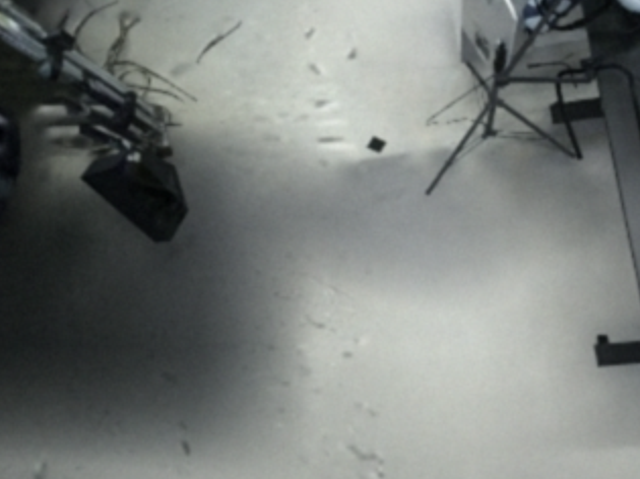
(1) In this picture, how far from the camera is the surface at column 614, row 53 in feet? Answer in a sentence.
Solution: It's about 4.9 ft away.
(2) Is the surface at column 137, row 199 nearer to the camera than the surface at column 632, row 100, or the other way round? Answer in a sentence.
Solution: The surface at column 632, row 100 is in front.
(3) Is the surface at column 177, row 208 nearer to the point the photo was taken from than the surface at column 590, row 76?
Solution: no
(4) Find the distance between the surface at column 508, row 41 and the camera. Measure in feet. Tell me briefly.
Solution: Around 5.3 ft.
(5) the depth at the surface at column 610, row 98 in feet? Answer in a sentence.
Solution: It's roughly 4.9 ft from the lens.
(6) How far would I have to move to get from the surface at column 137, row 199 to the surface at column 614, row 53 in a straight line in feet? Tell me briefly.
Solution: 5.3 ft or so.
